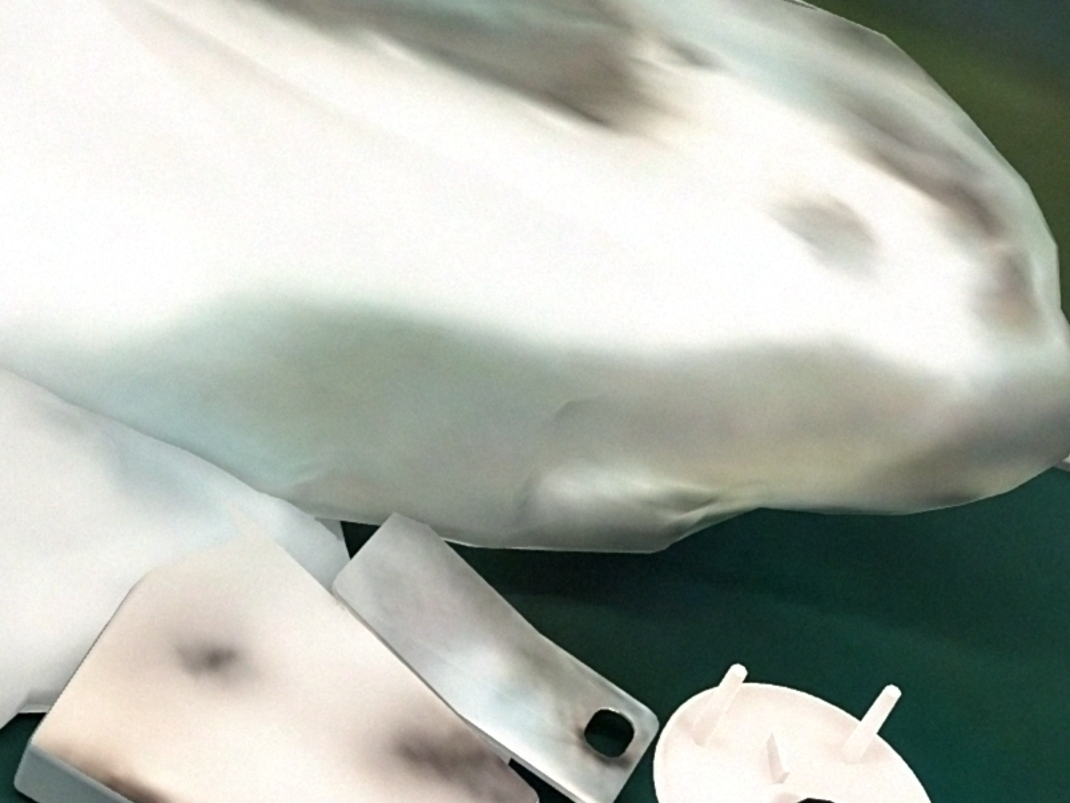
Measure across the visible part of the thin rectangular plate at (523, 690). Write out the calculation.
Actual size ≈ 10.5 cm
Opposite edges: (356, 553), (628, 777)
Size in pixels = √((628 - 356)² + (777 - 553)²) = 352 px
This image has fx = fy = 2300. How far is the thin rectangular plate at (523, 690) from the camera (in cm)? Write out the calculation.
Depth = focal length · actual size / size in pixels = 2300 · 10.5 / 352 = 68.6 cm
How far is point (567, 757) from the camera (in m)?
0.682
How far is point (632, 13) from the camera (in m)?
0.737
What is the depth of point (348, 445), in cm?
70.3
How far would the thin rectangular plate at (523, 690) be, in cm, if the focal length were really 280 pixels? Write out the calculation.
Depth = focal length · actual size / size in pixels = 280 · 10.5 / 352 = 8.4 cm
